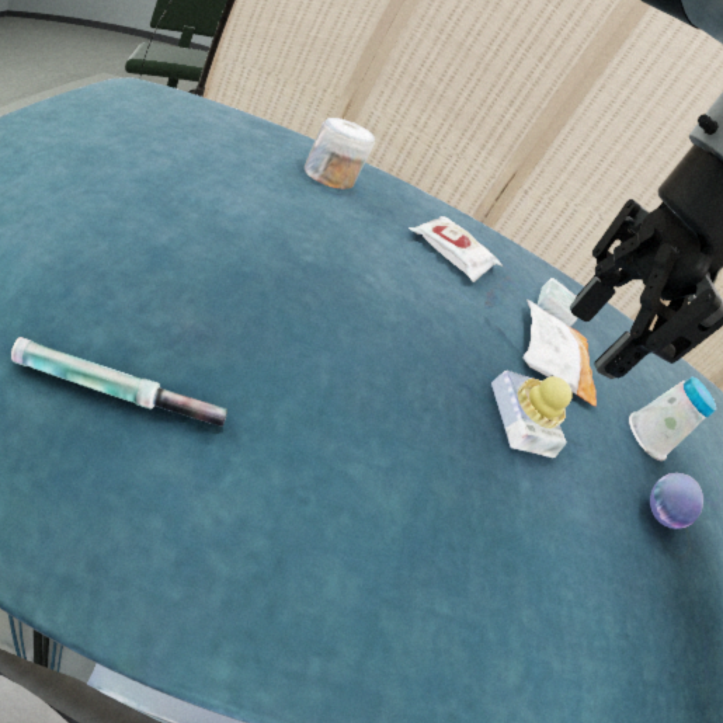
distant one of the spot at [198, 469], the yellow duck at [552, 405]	the yellow duck at [552, 405]
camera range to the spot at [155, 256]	342mm
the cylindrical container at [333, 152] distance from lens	515mm
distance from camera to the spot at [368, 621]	215mm
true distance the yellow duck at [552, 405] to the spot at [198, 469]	270mm
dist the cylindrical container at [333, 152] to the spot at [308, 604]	488mm
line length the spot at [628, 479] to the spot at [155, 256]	492mm
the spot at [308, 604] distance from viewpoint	210mm
